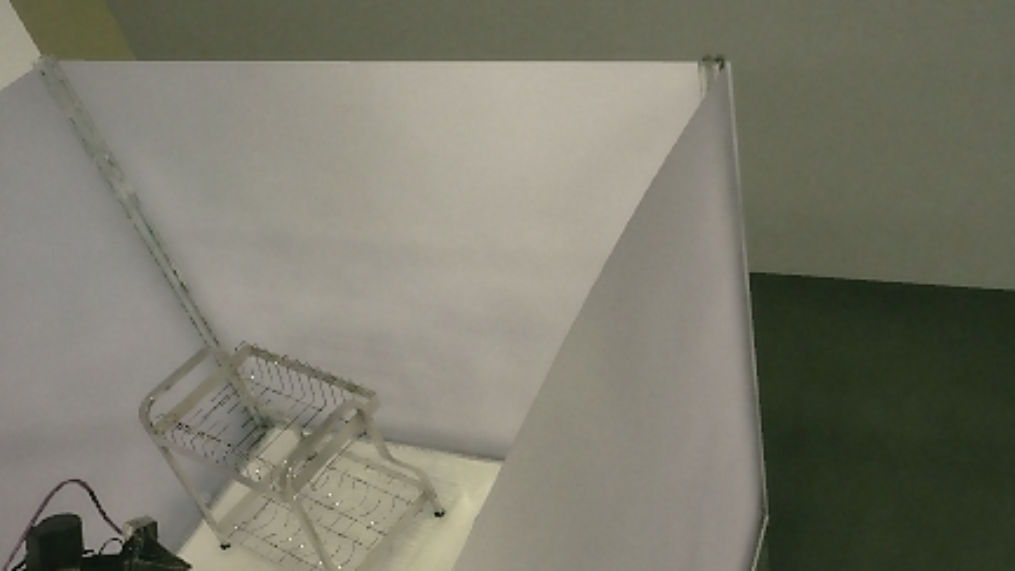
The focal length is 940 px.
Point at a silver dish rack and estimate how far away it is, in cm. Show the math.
Location: (365, 419)
Edges: (176, 371), (389, 545)
Span in pixels = √((389 - 176)² + (545 - 371)²) = 275 px
Real span ≈ 52.0 cm
Distance = focal length · real span / span in pixels = 940 · 52.0 / 275 = 177.7 cm
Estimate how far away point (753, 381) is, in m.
1.66
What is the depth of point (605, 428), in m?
0.96
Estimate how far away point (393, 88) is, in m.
1.47
